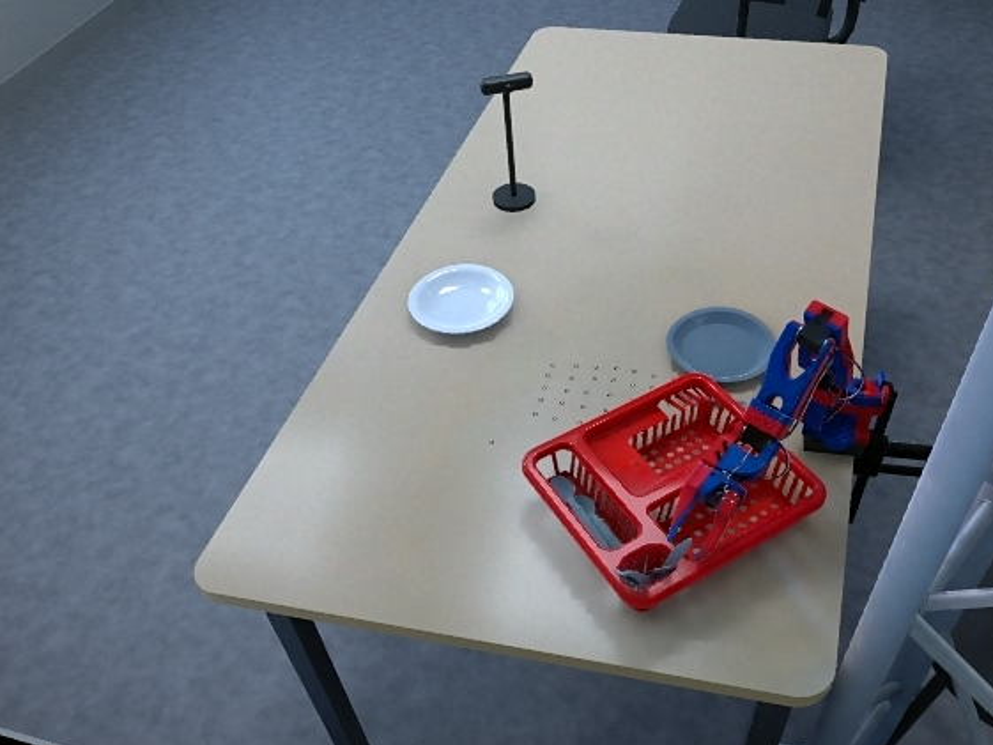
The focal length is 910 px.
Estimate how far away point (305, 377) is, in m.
2.458
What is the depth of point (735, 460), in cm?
108.1
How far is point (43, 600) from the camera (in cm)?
201.6
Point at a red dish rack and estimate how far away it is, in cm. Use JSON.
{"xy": [627, 492], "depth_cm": 114.1}
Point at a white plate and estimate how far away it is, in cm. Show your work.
Position in the image: (469, 289)
Edge pixels: (409, 299), (512, 299)
Span in pixels = 512 - 409 = 103 px
Physical span ≈ 16.8 cm
Depth = focal length × physical span / span in pixels = 910 × 16.8 / 103 = 148.4 cm
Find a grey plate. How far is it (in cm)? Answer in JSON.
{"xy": [694, 340], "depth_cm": 141.8}
